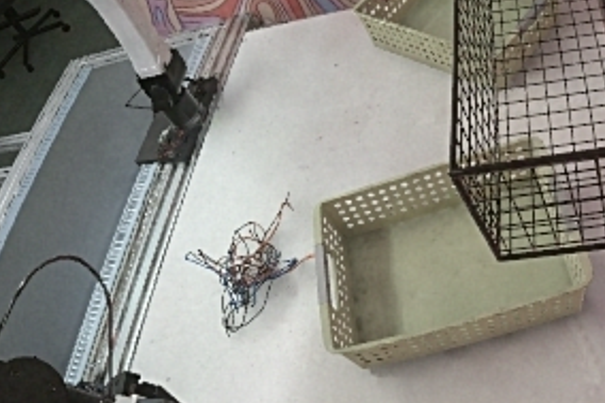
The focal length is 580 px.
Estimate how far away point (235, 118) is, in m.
1.026
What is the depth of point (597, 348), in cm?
56.6
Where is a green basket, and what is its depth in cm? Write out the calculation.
Pixel: (422, 263)
Opposite edges: (420, 168), (468, 342)
Span in pixels = sqrt((468 - 420)^2 + (342 - 168)^2) = 180 px
Physical span ≈ 21.6 cm
Depth = focal length * physical span / span in pixels = 580 * 21.6 / 180 = 69.6 cm
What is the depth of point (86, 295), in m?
0.903
